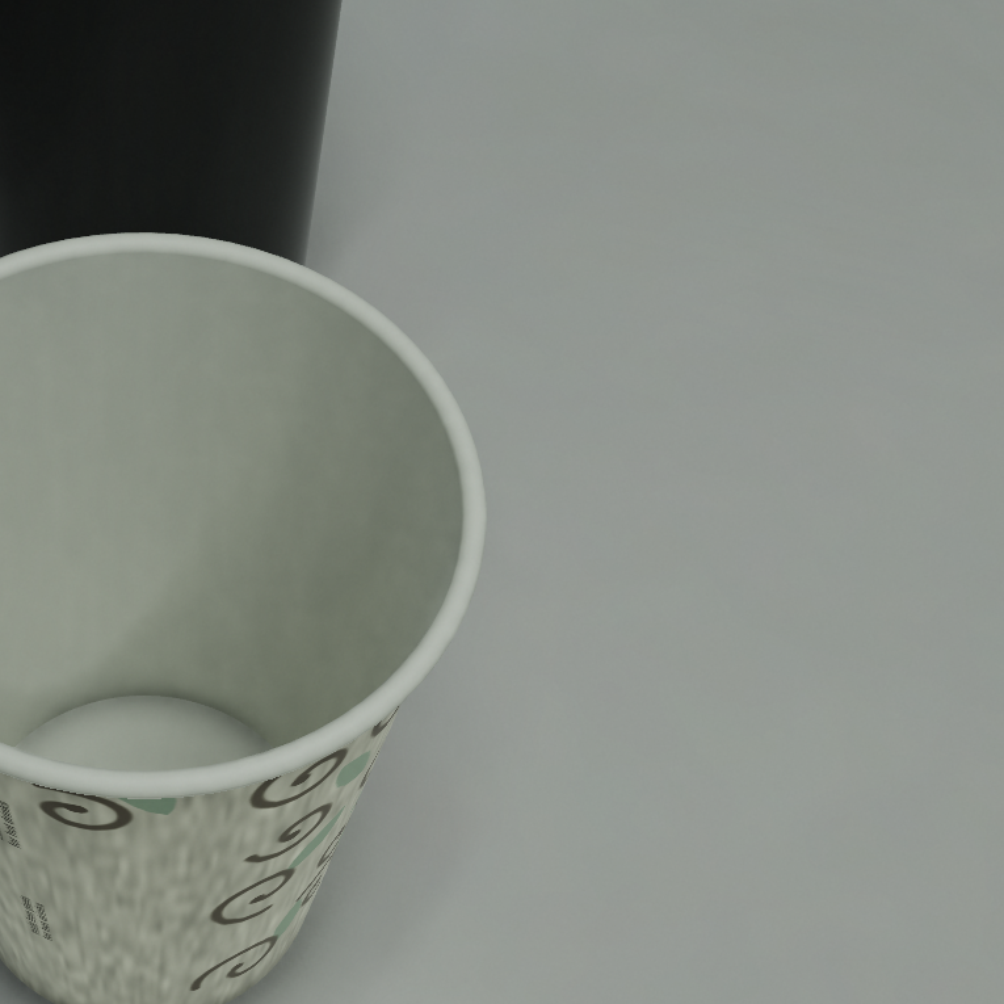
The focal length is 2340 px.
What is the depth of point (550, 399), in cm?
47.5
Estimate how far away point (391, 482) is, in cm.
34.7
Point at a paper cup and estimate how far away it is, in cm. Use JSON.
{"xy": [208, 683], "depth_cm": 41.5}
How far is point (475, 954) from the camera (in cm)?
40.4
